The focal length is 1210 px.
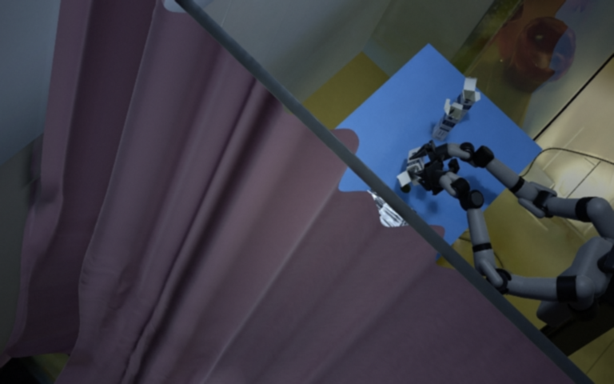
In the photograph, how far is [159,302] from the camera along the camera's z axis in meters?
3.35

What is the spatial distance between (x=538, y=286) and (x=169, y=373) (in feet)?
3.99

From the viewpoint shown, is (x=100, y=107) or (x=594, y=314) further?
(x=594, y=314)

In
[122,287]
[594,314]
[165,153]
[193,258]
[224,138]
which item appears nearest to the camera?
[224,138]

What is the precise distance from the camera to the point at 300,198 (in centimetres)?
246.3

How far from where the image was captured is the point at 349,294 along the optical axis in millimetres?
2466

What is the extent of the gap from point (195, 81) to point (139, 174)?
1.687 ft

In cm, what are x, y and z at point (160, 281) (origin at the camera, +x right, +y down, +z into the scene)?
(-39.1, 23.8, 323.1)

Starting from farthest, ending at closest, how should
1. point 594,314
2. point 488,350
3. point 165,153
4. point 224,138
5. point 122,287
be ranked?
point 594,314 → point 122,287 → point 165,153 → point 224,138 → point 488,350

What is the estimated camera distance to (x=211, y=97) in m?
2.38

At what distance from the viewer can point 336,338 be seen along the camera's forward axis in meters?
2.75

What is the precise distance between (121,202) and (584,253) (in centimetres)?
174.9

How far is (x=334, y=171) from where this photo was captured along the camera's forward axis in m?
2.32

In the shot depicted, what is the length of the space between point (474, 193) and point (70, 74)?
1706 millimetres

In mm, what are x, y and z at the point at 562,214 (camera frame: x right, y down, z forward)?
(888, 79, 4215)

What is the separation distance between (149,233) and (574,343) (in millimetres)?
1972

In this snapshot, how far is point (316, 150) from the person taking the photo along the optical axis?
7.366 feet

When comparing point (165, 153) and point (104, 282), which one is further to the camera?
point (104, 282)

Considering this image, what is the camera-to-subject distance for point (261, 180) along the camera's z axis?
2419mm

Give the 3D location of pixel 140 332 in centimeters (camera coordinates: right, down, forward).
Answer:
(-49.4, 41.6, 359.5)

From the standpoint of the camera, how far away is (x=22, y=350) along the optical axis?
4443 mm

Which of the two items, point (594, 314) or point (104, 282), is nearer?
point (104, 282)

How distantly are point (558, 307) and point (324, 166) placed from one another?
2091 mm
